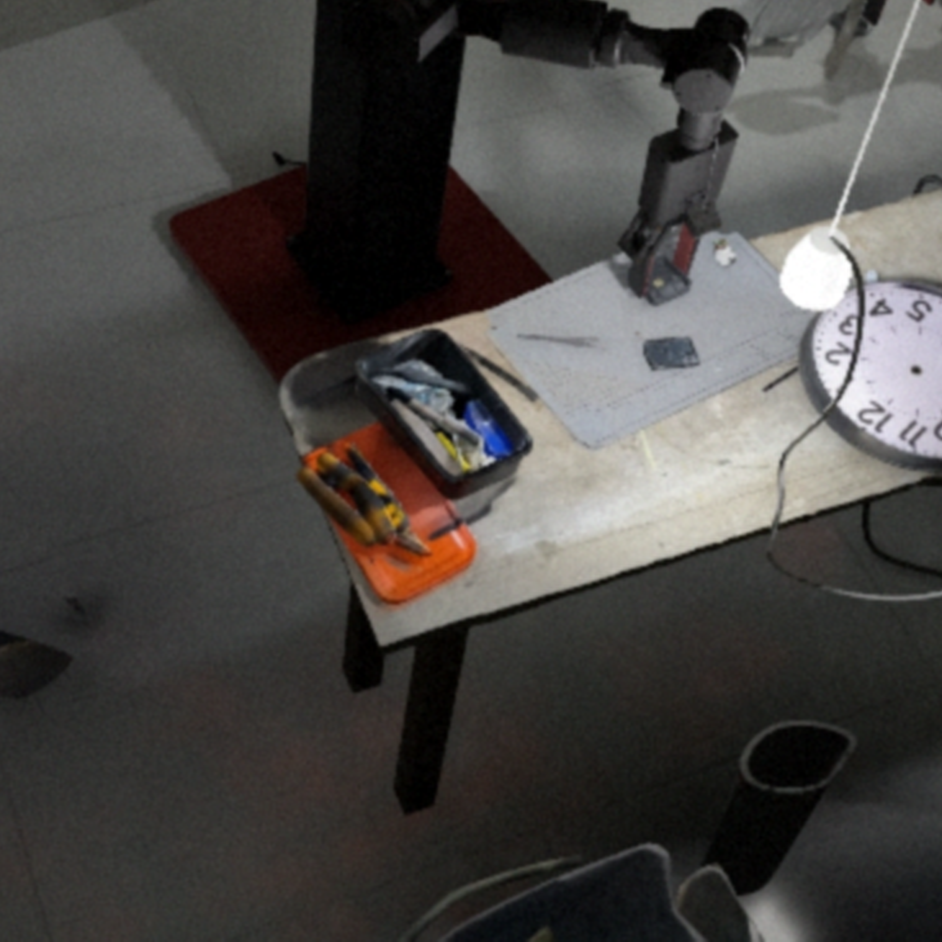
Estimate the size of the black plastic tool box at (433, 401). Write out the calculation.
Physical size ≈ 19.5 cm
Edges: (386, 345), (499, 481)
Apparent size = √((499 - 386)² + (481 - 345)²) = 177 px
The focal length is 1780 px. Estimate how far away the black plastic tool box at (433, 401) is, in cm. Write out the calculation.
Depth = focal length × physical size / apparent size = 1780 × 19.5 / 177 = 196.1 cm
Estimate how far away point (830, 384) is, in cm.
198.2
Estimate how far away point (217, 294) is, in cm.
270.3
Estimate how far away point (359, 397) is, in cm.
193.4
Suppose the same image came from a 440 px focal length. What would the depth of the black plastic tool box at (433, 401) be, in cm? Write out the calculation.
Depth = focal length × physical size / apparent size = 440 × 19.5 / 177 = 48.5 cm
